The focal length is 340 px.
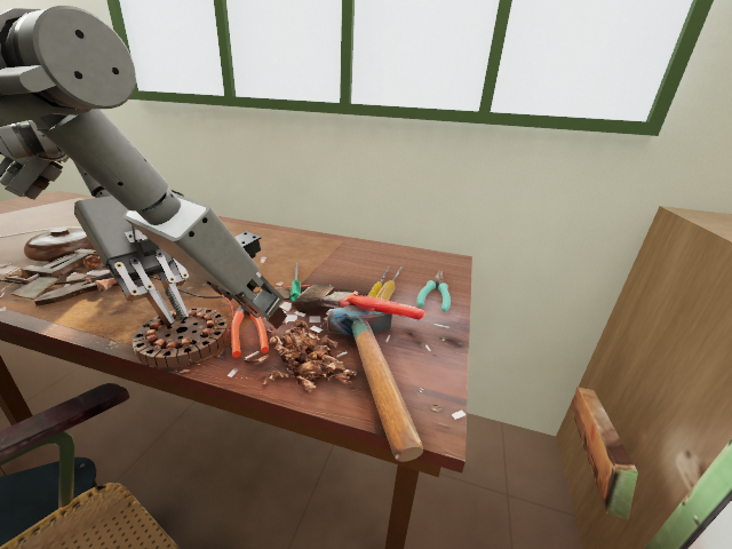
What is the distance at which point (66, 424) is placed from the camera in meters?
0.516

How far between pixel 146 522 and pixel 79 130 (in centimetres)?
61.4

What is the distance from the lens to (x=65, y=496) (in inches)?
21.96

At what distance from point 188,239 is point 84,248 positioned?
2.263ft

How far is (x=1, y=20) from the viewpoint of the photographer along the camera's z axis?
172 millimetres

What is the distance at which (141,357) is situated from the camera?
0.468m

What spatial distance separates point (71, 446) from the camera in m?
0.545

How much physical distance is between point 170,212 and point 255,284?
11.6 centimetres

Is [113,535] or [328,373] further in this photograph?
[113,535]

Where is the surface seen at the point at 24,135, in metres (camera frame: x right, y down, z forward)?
(-0.485, -0.197, 0.479)

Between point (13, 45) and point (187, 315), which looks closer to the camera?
point (13, 45)

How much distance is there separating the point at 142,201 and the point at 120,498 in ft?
1.917

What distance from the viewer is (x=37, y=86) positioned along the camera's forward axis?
161mm

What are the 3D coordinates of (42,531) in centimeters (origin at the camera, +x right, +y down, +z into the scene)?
(-50.6, 40.2, 52.8)

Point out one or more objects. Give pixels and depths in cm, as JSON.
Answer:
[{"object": "brown stator core", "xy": [205, 326], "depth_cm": 52.5}, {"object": "chair", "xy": [119, 522], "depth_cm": 54.5}, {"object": "red handled paint brush", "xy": [343, 299], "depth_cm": 58.4}, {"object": "hammer", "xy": [370, 352], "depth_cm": 47.8}, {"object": "red handled wire cutters", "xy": [241, 312], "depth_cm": 58.2}]

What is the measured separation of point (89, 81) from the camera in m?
0.178

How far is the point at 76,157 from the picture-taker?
0.793 ft

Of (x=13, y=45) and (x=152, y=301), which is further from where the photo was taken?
(x=152, y=301)
